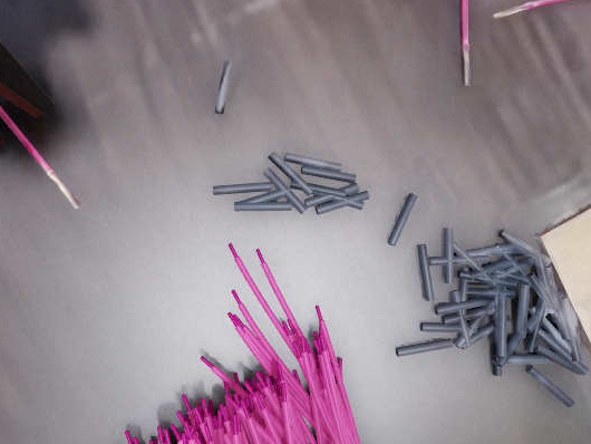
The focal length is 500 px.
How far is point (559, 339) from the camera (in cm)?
17.9
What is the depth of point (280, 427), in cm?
15.6
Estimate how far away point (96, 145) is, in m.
0.177
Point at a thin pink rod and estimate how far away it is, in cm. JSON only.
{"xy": [21, 135], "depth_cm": 17.3}
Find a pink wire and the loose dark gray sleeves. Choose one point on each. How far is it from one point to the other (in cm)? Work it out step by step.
Pink wire: pixel (467, 81), depth ≈ 18.8 cm
Loose dark gray sleeves: pixel (564, 346), depth ≈ 17.8 cm
Difference across the image ≈ 10.1 cm
Depth difference = 18.8 - 17.8 = 1.0 cm
Total distance = √(difference across the image² + depth difference²) = √(10.1² + 1.0²) = 10.1 cm
